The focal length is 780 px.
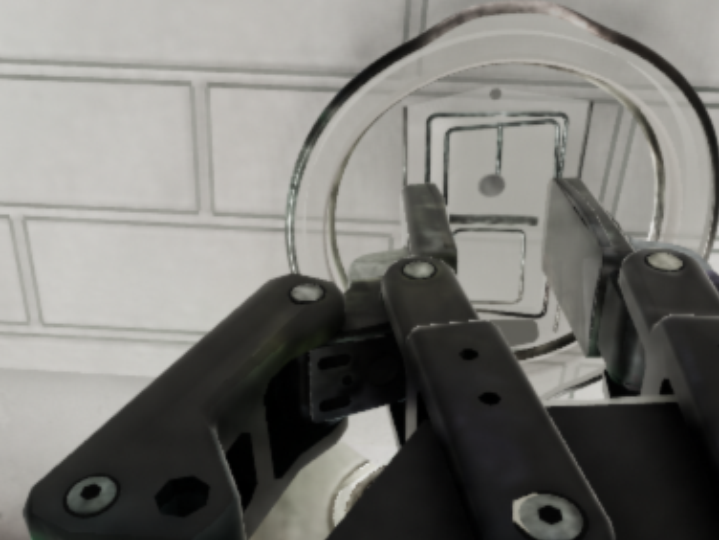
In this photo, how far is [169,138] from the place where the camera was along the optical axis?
0.19 m

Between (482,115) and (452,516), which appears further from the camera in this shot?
(482,115)

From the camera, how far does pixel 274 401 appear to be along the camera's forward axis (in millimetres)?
132

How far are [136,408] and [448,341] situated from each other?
4.0 cm

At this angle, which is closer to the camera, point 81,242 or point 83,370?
point 81,242

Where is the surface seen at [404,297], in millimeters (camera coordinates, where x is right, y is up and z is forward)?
(7, -4, 118)

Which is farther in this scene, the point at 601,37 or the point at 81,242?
the point at 81,242

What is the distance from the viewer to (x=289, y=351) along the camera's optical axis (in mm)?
112

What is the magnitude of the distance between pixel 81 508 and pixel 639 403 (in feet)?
0.22

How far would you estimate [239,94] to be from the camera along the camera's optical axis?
0.18 meters

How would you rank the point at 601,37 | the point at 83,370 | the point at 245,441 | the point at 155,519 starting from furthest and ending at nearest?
the point at 83,370 > the point at 601,37 > the point at 245,441 > the point at 155,519

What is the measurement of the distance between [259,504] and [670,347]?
5.9 centimetres

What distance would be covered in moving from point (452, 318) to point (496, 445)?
0.03 m

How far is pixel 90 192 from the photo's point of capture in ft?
0.64

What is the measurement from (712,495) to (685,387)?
0.01 meters

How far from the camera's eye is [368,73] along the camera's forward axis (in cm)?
14.9

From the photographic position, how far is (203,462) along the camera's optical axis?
0.09 meters

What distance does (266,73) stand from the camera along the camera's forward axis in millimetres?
180

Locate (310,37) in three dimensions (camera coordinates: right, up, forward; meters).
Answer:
(-0.011, 0.052, 0.176)

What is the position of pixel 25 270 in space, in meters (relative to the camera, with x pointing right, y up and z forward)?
(-0.090, 0.000, 0.206)

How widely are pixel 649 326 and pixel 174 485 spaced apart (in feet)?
0.22

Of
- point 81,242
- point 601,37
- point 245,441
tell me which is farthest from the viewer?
point 81,242

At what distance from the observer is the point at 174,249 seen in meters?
0.20
